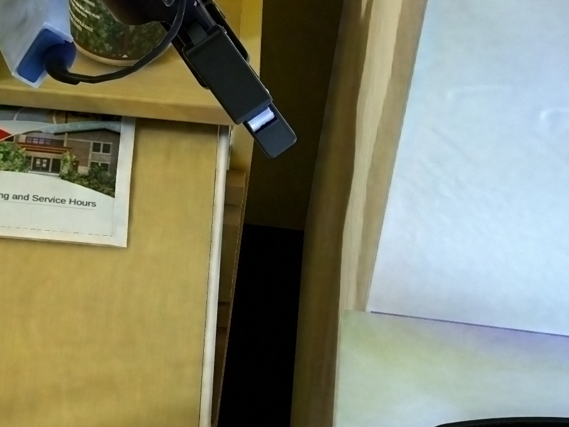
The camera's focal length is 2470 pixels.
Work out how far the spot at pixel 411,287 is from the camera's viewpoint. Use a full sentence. In this image, the depth of the spot at pixel 411,287 is roughly 1.70 m.
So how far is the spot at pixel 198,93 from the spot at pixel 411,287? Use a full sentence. The direct distance between the spot at pixel 198,93 and the spot at pixel 411,287 works out to 0.32 m.
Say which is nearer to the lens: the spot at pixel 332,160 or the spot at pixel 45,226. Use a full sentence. Of the spot at pixel 45,226 and the spot at pixel 332,160, the one nearer the lens is the spot at pixel 45,226.
